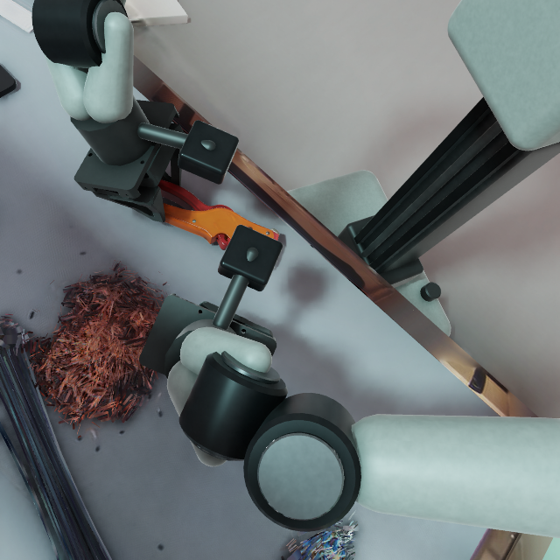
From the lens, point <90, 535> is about 444 mm away.
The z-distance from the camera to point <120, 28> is 372 mm.
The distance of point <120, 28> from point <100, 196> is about 164 mm.
